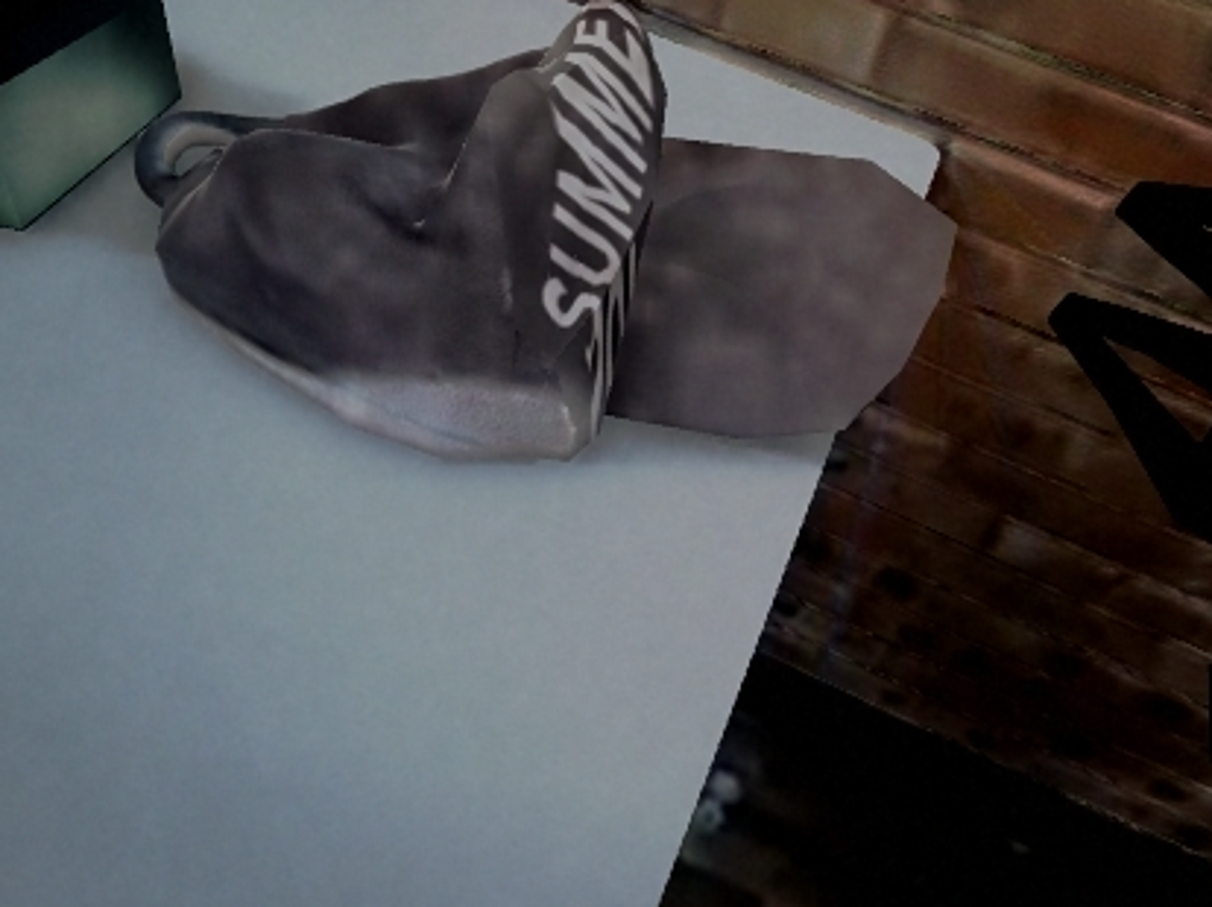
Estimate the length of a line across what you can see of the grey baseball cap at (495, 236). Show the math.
Actual size ≈ 25.0 cm
Edge pixels: (164, 274), (912, 190)
Apparent size = sqrt((912 - 164)^2 + (274 - 190)^2) = 753 px
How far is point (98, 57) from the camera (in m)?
0.324
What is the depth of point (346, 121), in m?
0.309
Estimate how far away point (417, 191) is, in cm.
24.2
